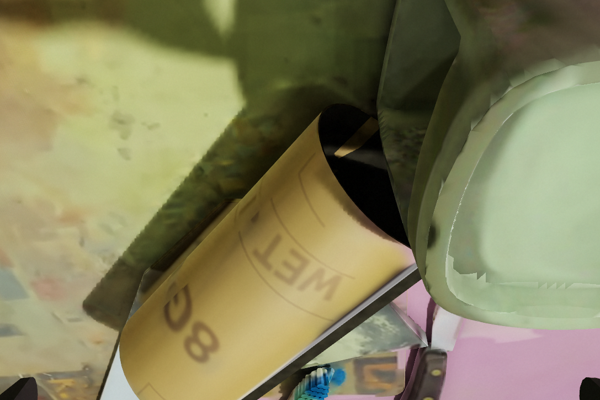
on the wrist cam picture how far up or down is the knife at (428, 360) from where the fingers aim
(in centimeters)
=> Approximately 11.3 cm down.
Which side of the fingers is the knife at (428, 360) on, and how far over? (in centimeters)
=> From here, 7.1 cm to the right.
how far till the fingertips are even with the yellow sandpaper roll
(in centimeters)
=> 7.8 cm.
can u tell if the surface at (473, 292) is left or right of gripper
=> Right, as far as I can tell.
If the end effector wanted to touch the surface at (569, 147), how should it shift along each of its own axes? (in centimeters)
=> The move is 6.0 cm to the right, 3.4 cm up and 3.0 cm forward.
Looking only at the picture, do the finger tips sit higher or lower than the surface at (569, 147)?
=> In the picture, the finger tips appear lower than the surface at (569, 147).
